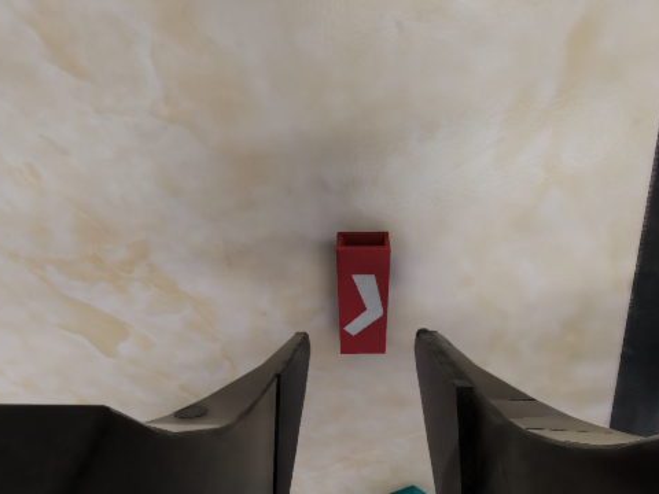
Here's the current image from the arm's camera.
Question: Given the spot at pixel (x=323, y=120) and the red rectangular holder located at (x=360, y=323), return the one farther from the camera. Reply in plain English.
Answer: I'd go with the red rectangular holder located at (x=360, y=323).

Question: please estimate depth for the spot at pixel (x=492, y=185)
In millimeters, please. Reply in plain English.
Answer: 139 millimeters from the camera.

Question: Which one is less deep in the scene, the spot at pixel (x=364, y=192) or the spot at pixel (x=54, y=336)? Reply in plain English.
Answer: Pretty sure it's the spot at pixel (x=364, y=192).

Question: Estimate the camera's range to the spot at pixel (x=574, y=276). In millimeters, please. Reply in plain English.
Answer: Roughly 159 millimeters from the viewpoint.

